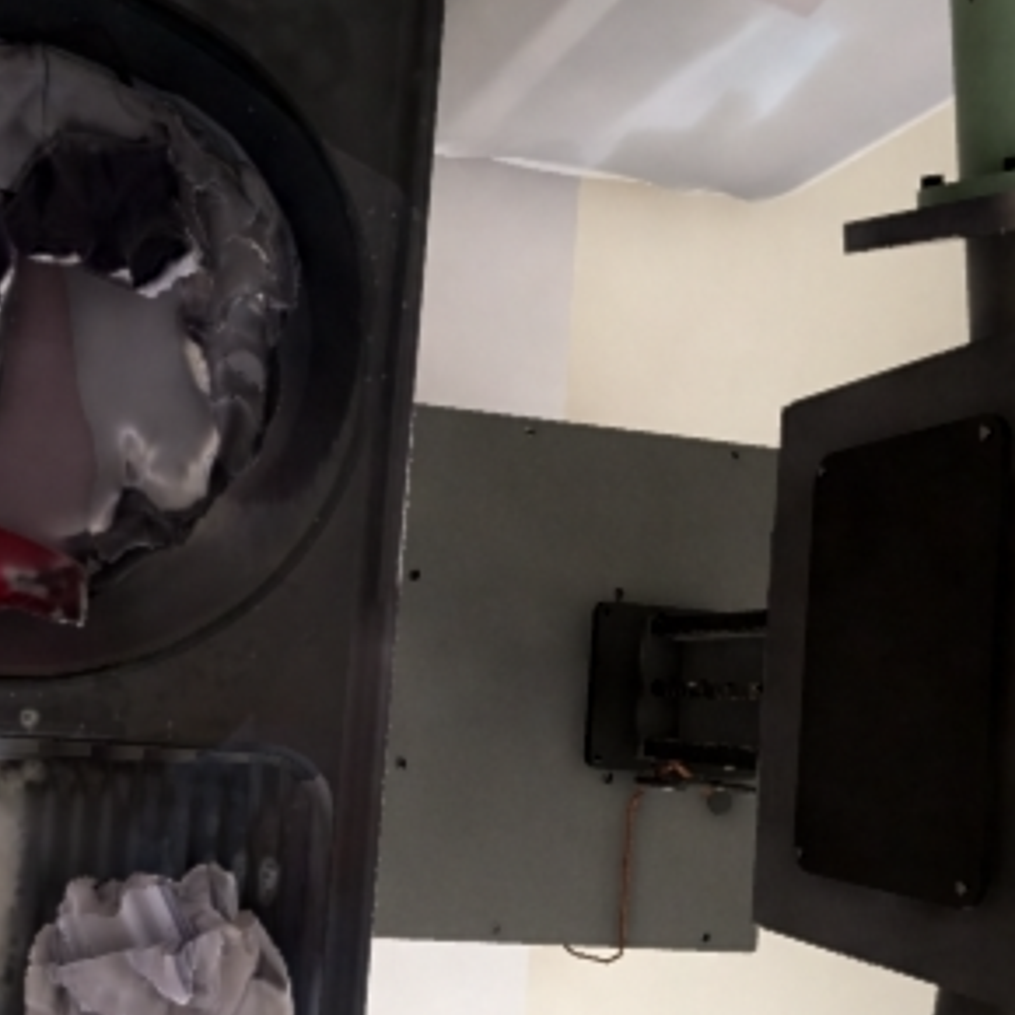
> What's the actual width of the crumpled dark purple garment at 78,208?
5.2 in
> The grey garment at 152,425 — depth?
40.8 in
